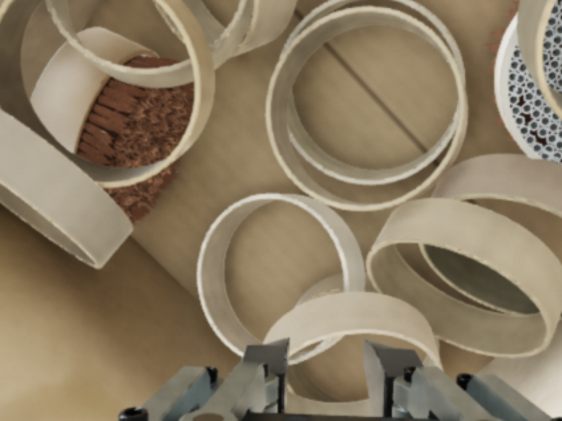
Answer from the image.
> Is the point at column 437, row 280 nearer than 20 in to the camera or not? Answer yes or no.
yes
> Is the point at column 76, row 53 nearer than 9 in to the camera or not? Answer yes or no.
no
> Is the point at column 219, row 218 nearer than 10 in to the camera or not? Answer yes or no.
no
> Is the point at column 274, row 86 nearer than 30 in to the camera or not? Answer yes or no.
yes
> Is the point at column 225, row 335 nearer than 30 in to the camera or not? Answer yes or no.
yes
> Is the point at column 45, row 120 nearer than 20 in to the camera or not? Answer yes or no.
yes
